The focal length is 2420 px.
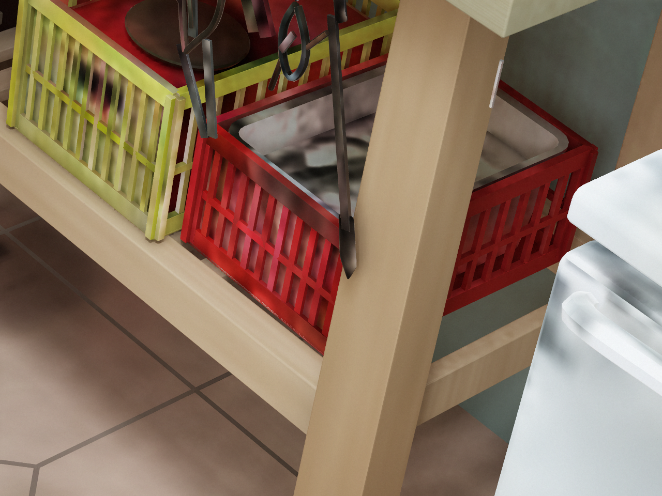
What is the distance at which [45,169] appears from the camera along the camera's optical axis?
2531 millimetres

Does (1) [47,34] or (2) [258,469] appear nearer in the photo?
(1) [47,34]

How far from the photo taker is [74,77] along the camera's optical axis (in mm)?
2471

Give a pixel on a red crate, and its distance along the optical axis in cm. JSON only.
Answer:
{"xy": [264, 234], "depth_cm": 237.1}

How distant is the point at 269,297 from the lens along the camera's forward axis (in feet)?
7.858

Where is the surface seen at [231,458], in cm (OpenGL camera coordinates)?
(-11.4, -24.2, -278.2)

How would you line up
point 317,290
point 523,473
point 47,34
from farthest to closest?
1. point 47,34
2. point 317,290
3. point 523,473

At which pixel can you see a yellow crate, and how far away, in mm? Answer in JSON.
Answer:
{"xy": [98, 108], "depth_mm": 2458}

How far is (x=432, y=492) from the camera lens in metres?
2.792

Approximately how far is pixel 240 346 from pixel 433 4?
502 mm

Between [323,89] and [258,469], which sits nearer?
[323,89]

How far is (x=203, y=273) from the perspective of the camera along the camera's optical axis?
243.4 centimetres

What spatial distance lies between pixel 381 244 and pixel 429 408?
0.270 metres

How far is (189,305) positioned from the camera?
242.1cm

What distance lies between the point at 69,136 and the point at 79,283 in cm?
50.8

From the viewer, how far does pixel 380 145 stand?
2127mm

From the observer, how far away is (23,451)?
273.4 centimetres

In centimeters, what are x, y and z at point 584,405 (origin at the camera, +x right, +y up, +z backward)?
(18.1, -11.2, -172.4)

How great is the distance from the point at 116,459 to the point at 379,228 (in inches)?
27.59

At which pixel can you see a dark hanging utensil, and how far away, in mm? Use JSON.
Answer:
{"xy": [349, 259], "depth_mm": 2183}
